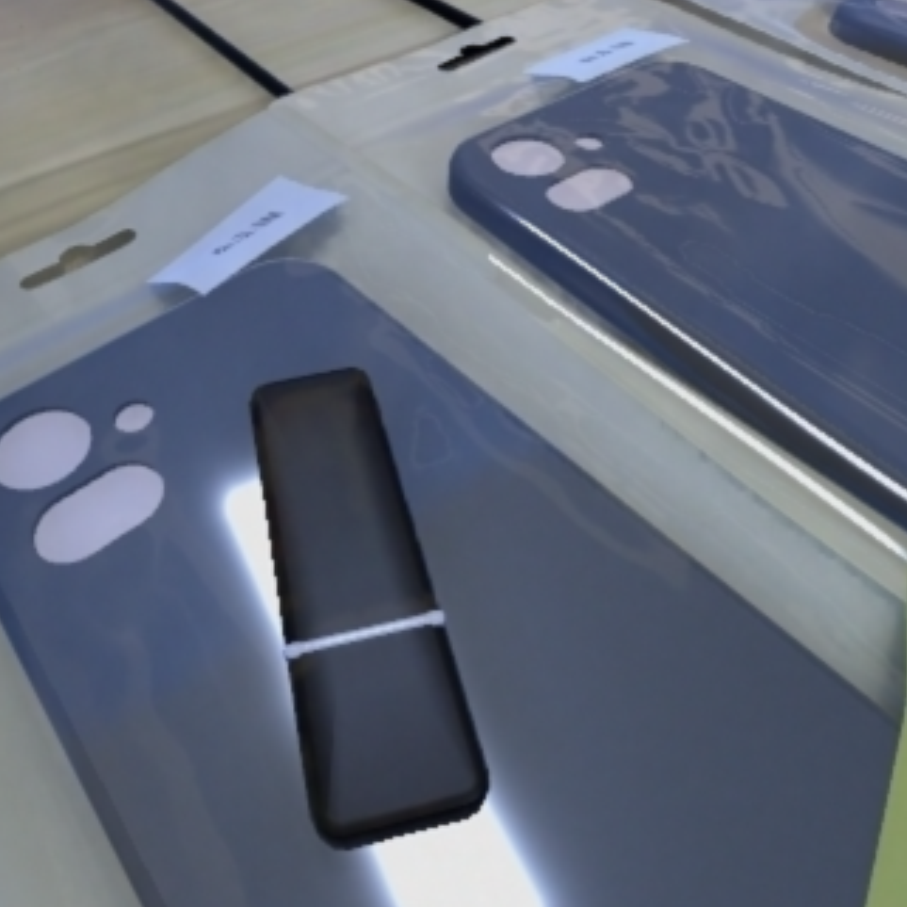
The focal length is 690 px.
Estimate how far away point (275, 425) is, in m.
0.095
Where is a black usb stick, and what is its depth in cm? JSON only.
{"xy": [365, 747], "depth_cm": 6.9}
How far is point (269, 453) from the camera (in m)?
0.092
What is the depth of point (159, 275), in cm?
13.5
